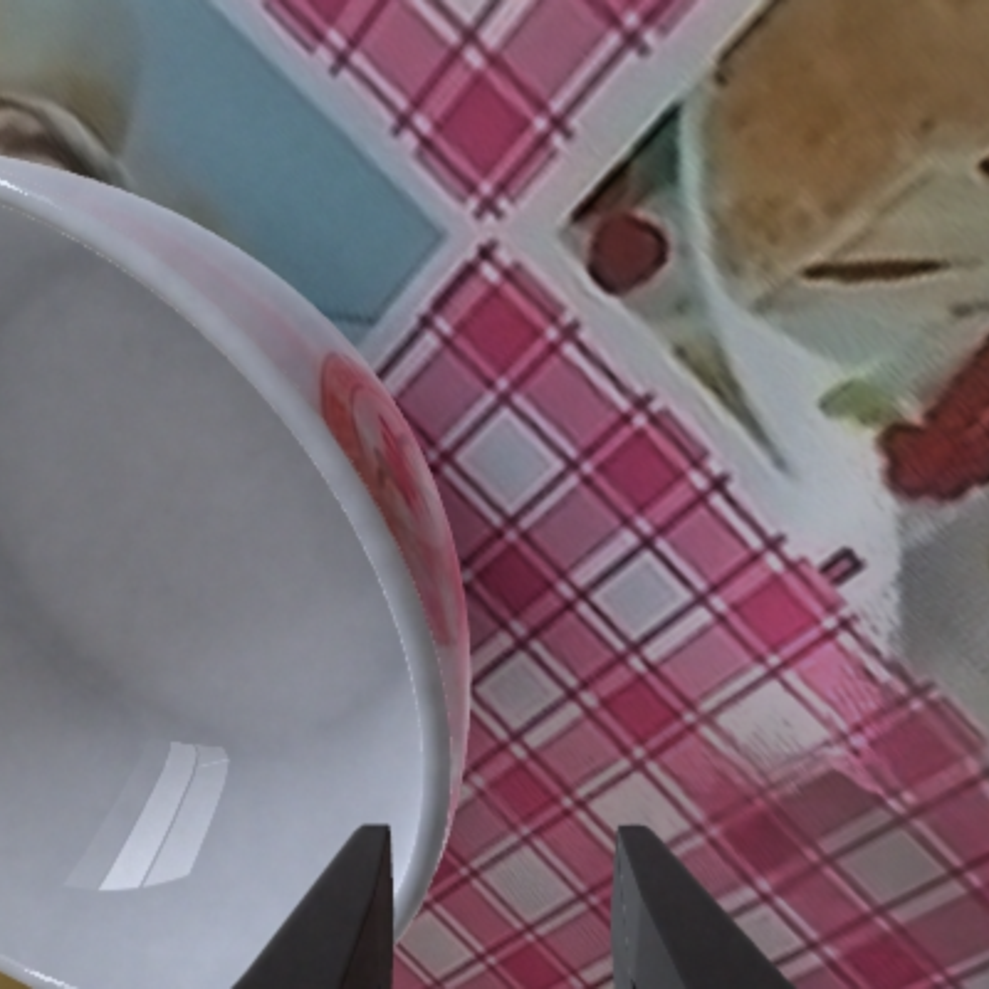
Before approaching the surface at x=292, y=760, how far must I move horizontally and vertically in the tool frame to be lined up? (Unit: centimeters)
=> The sideways and vertical offset from the gripper's axis to the surface at x=292, y=760 is 3.0cm left and 2.8cm down.
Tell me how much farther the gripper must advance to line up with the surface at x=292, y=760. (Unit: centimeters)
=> Ignoring sideways offset, the surface at x=292, y=760 is ahead of the fingertips along the approach axis by 5.5cm.
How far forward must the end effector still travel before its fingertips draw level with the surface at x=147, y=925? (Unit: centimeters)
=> The remaining forward travel before the fingers are even with the surface at x=147, y=925 is 3.7cm.
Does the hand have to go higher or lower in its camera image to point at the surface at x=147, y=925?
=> Aiming the end effector at the surface at x=147, y=925 requires, in the camera image, a move down.
